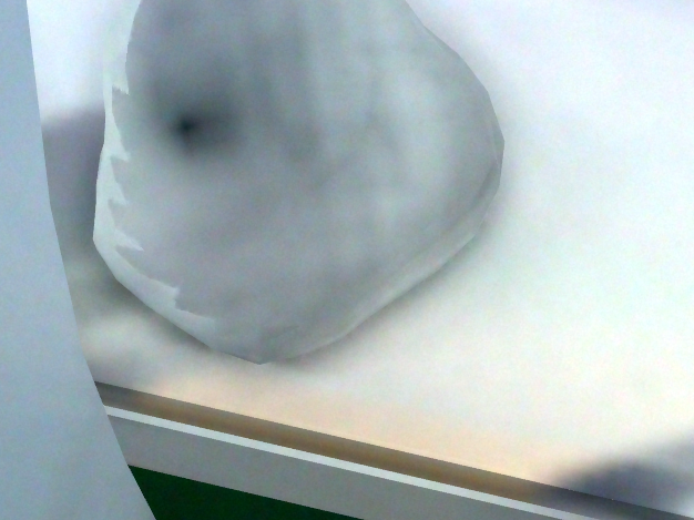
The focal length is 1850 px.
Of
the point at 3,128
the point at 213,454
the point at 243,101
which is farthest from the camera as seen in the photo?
the point at 213,454

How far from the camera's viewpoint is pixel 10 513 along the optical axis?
24.0 cm

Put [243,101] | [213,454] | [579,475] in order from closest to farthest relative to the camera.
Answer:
[243,101], [579,475], [213,454]

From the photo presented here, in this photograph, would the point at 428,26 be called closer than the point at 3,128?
No

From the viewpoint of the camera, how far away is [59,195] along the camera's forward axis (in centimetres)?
35.8

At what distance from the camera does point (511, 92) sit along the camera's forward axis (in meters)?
0.368

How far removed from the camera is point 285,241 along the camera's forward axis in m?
0.321

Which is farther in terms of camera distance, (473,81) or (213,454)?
(213,454)

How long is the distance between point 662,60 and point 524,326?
0.064 m

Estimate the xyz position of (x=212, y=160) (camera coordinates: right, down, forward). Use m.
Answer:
(-0.023, -0.017, 0.319)

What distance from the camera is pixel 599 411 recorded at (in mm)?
345

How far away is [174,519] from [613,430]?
407 mm

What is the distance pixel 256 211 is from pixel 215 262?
0.45 inches

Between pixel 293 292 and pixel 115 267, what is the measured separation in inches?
1.39

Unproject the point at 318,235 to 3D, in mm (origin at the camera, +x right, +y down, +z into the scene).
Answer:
(-5, -4, 321)

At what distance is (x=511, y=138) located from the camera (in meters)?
0.365

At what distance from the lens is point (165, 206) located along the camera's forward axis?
32.0 centimetres

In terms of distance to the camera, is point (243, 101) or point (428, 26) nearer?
point (243, 101)

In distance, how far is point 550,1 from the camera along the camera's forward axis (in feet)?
1.233

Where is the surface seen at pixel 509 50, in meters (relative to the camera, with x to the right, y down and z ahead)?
(0.033, -0.042, 0.372)

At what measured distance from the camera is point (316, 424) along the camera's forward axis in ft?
1.125

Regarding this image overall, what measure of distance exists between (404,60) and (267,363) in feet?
0.205

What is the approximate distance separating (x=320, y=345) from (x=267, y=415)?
1.7cm
